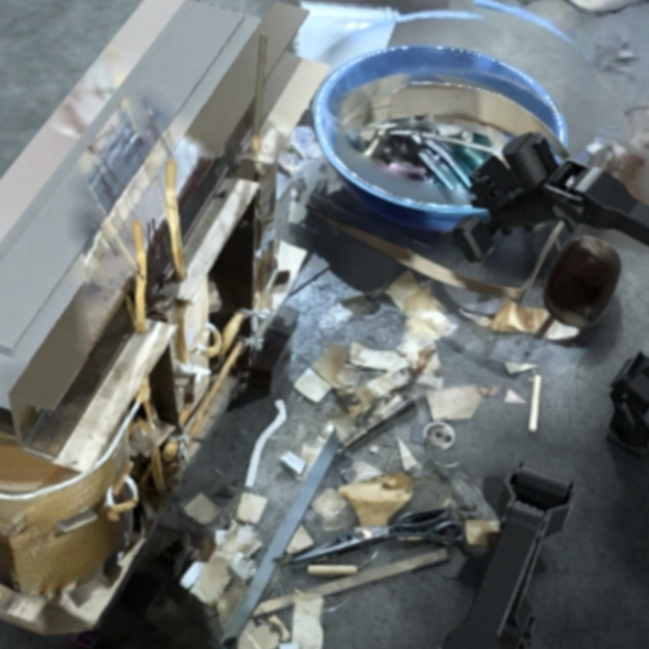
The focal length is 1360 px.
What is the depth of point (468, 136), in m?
2.563
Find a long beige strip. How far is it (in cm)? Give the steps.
Location: (291, 601)
Endpoints: (255, 610), (446, 553)
Apparent size = √((446 - 255)² + (610 - 553)²) = 199 px
Real size ≈ 29.1 cm
Depth = focal length × real size / apparent size = 1360 × 29.1 / 199 = 198.9 cm
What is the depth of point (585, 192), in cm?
185.0
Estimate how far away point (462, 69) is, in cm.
263.0
